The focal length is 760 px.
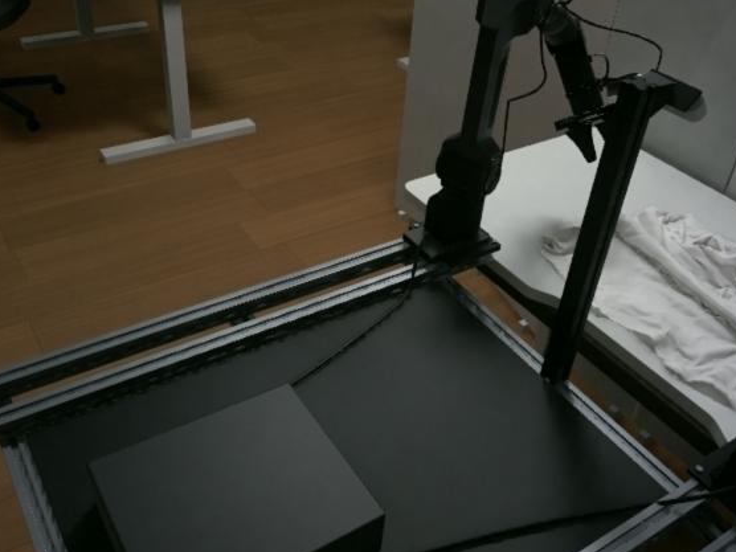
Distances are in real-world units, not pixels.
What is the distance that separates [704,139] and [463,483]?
1.066 m

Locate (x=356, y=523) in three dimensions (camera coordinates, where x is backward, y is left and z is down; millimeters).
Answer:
(-827, 12, 267)

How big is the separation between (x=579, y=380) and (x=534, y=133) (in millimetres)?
726

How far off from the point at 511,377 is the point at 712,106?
0.873 m

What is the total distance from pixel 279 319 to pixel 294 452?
0.977 feet

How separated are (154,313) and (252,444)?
152.0 cm

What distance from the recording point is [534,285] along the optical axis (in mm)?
1328

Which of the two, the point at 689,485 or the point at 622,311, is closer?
the point at 689,485

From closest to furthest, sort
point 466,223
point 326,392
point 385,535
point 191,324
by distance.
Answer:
point 385,535, point 326,392, point 191,324, point 466,223

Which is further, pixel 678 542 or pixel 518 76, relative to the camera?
pixel 518 76

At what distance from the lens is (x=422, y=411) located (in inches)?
41.49

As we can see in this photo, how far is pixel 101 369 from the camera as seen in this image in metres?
2.130

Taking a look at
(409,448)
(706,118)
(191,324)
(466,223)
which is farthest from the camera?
(706,118)

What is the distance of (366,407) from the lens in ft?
3.455

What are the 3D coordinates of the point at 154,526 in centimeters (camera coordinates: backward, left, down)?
(-80.9, 22.5, 26.4)

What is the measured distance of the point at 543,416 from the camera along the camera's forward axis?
41.74 inches

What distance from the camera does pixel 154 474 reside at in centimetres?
86.0

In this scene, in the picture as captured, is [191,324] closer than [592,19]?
Yes

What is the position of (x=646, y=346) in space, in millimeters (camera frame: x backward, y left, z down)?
(-1217, -445, 112)

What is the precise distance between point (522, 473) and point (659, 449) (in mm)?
1217

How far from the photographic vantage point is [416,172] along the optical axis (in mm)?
2674

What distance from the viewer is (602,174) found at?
914mm

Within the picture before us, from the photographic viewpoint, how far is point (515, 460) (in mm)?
997
